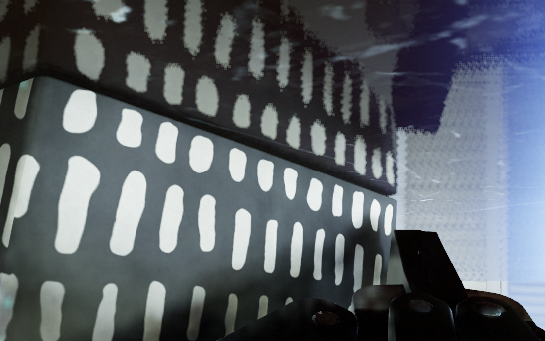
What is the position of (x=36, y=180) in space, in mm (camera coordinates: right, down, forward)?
(-38, 2, 108)

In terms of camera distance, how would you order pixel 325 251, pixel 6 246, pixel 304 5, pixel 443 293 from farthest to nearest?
pixel 325 251 > pixel 443 293 > pixel 6 246 > pixel 304 5

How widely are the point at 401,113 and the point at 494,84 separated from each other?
2.0 centimetres

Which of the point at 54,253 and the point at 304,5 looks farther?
the point at 54,253

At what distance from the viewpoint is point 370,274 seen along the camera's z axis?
0.568 feet

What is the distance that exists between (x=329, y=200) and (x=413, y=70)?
67 mm

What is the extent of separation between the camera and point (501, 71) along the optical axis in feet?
0.325

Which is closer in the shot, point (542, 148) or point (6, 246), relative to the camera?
point (6, 246)

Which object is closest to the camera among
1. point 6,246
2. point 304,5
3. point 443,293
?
point 304,5

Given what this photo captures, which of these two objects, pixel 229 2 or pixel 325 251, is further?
pixel 325 251

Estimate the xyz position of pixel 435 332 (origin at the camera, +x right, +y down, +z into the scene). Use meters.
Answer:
(0.028, 0.028, 0.113)

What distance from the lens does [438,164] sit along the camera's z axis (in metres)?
0.151

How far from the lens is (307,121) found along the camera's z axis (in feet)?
0.421

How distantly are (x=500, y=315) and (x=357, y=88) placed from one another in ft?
0.161

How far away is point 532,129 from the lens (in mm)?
123

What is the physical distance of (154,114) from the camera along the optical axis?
127mm

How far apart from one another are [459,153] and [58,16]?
3.43 inches

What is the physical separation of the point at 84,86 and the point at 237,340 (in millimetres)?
52

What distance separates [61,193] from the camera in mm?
111

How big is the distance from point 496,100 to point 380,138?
30mm

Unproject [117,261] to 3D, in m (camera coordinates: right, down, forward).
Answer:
(-0.027, 0.016, 0.117)

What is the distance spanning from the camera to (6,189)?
0.108 meters

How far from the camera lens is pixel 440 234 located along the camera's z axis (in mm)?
245
